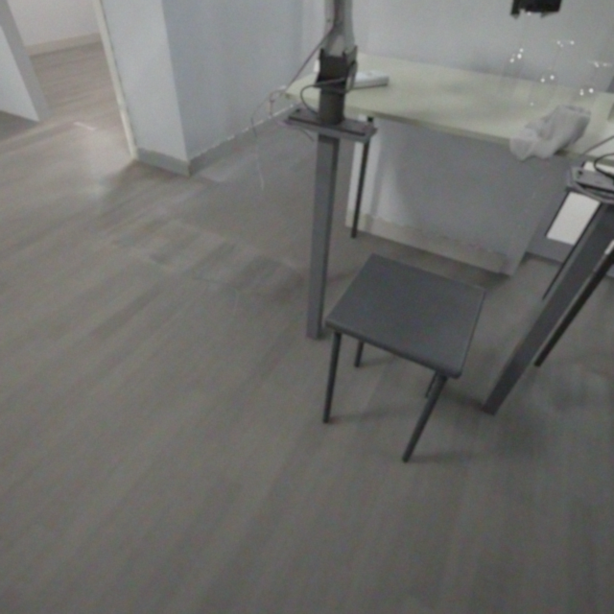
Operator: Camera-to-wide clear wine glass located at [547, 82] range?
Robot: 1.033 m
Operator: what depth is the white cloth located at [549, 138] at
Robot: 0.899 m
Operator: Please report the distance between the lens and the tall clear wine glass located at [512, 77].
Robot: 1.058 m
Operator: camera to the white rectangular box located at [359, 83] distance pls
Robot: 1.142 m
